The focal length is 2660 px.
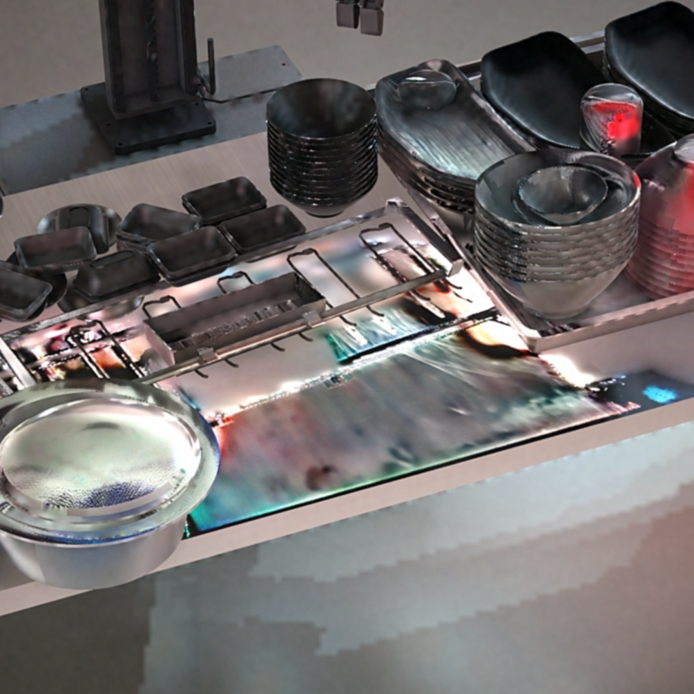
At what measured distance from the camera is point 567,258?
3.04m

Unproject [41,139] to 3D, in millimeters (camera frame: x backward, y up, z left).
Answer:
(-4180, 326, 481)

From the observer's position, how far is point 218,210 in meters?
3.32

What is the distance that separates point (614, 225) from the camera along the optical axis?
3033 mm

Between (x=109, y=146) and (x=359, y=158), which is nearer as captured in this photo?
(x=359, y=158)

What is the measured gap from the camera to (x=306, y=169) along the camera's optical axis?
3.24 m

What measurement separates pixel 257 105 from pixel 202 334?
118.0cm

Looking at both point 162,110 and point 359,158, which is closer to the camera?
point 359,158

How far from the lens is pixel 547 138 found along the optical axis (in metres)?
3.31

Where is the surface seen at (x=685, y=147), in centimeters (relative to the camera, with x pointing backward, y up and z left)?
(-313.5, 23.6, -40.0)

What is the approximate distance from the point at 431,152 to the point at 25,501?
0.81 meters

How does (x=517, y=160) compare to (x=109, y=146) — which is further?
(x=109, y=146)

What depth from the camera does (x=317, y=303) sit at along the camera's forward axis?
3115 mm

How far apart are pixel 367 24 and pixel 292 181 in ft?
0.92

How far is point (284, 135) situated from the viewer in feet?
10.59

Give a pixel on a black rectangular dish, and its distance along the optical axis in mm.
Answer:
(117,274), 3146 mm

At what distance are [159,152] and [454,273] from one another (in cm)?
109.2

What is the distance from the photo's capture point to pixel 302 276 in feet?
10.58
